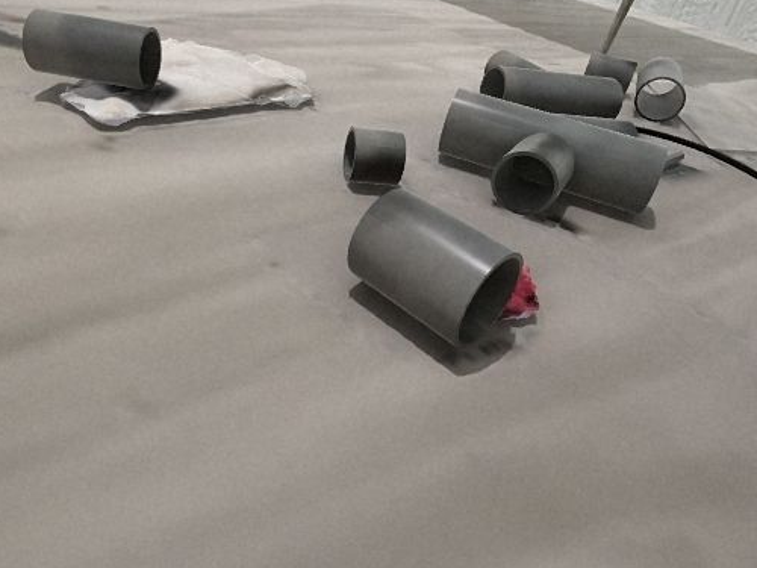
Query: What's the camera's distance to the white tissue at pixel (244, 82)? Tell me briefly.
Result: Maybe 33.6 cm.
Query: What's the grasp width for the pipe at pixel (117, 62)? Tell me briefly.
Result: Roughly 2.9 cm.
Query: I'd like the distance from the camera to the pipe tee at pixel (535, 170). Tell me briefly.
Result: The depth is 29.6 cm.
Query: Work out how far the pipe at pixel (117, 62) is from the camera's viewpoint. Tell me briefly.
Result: Approximately 27.9 cm.
